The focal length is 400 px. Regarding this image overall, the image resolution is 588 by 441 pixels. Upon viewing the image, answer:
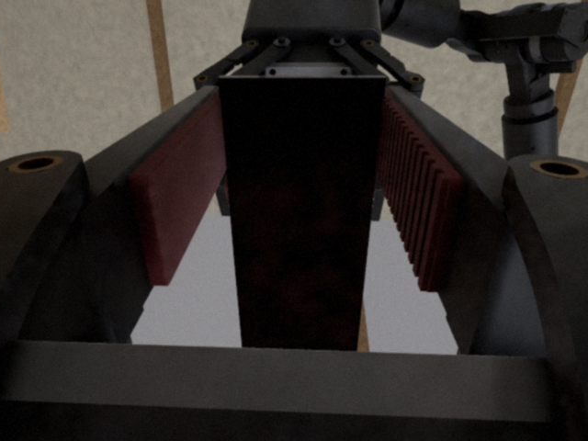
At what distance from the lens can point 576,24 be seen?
0.48m

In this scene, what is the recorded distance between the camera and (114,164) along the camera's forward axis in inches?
2.46

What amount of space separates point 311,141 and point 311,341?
0.260ft

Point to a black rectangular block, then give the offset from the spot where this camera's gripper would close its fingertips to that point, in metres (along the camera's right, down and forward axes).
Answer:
[271, 156], offset (-0.009, 0.011, -0.008)

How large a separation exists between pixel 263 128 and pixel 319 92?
0.73 inches

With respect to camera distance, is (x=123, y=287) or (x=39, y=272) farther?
(x=123, y=287)

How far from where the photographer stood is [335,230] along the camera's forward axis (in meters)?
0.13

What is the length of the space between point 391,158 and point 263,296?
0.07 metres

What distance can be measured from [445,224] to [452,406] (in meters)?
0.04

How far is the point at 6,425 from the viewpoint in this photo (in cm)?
2.4

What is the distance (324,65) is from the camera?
0.24 meters

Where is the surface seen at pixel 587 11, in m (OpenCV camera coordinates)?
(0.349, -0.249, 0.482)

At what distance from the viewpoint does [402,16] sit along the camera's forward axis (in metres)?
0.48

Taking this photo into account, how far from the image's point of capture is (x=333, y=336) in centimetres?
15.2

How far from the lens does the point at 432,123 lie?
8.3 centimetres

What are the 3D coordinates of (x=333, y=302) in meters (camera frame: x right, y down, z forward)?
(0.014, 0.029, 0.144)

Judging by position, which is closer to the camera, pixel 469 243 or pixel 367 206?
pixel 469 243
